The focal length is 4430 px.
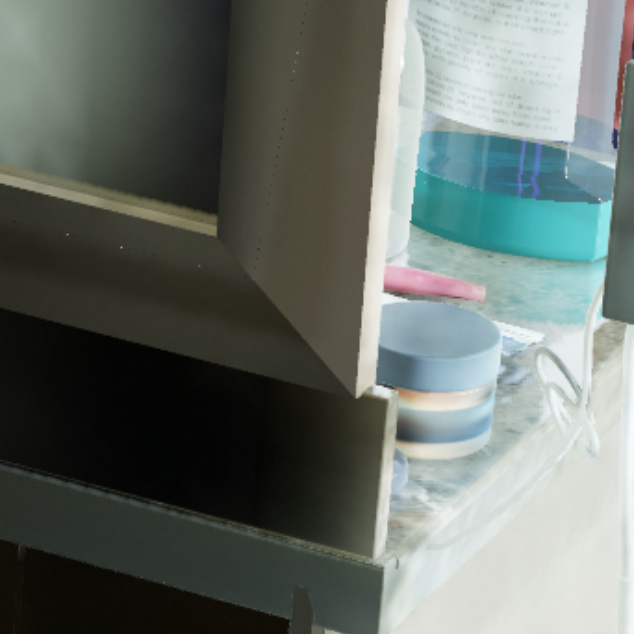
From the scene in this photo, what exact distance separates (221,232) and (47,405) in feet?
0.460

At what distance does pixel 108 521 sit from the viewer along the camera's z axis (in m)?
2.016

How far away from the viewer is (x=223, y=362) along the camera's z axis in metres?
1.956

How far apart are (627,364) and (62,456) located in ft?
0.927

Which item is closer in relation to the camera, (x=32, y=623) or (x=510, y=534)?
(x=510, y=534)

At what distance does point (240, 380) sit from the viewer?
77.27 inches

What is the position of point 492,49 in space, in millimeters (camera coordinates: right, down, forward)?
(90, -138, 2282)

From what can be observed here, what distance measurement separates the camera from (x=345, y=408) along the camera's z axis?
1.944m

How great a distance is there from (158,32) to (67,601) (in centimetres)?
82.3

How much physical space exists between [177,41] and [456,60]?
1.318ft

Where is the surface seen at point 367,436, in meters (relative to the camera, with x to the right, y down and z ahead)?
(0.022, 0.052, 1.944)

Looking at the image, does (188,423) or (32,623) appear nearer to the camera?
(188,423)

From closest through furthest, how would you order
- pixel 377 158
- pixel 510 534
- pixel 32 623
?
pixel 377 158
pixel 510 534
pixel 32 623

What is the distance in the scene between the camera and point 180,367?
1974 mm

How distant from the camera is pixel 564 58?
2.275 meters

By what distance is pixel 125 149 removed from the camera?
76.61 inches

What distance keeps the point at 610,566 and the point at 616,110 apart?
243 millimetres

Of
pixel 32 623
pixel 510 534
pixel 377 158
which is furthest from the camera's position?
pixel 32 623

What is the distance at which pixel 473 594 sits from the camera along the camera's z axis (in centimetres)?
216.3

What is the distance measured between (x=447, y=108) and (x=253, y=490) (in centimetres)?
39.1

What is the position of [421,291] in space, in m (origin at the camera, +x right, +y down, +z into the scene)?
(0.053, -0.013, 2.259)

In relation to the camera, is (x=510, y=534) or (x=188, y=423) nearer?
(x=188, y=423)

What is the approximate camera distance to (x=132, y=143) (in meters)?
1.943
